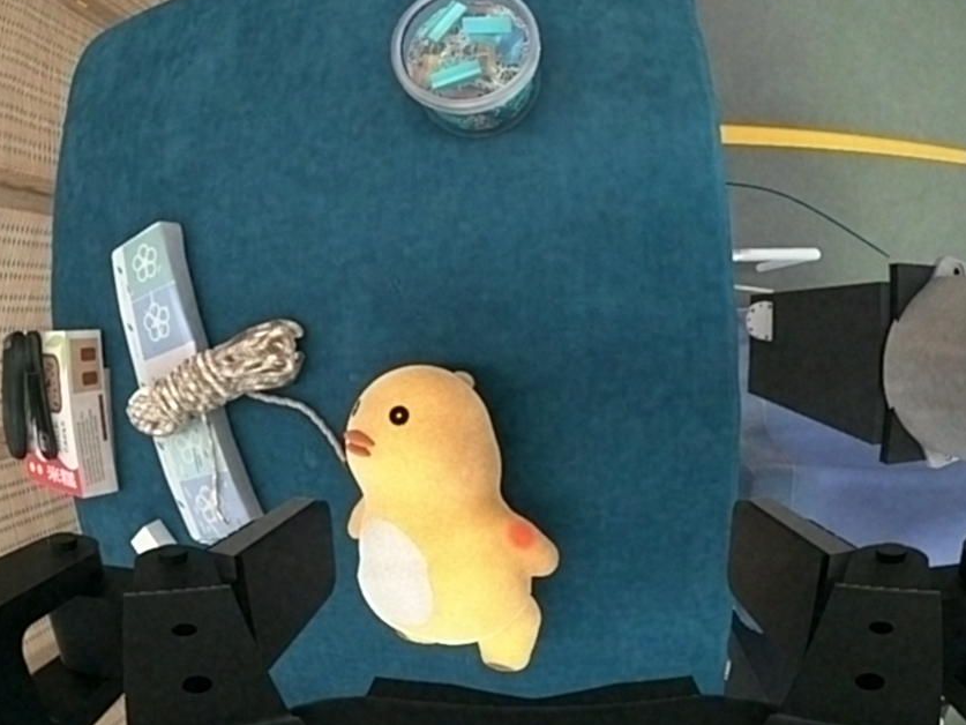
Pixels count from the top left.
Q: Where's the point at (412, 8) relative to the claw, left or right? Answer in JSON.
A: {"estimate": "left"}
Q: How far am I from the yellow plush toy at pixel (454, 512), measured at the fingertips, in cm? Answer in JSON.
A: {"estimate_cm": 21.0}
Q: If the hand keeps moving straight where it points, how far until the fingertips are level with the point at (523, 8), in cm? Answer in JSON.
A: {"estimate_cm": 19.3}
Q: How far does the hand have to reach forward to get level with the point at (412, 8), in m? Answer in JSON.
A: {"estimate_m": 0.196}
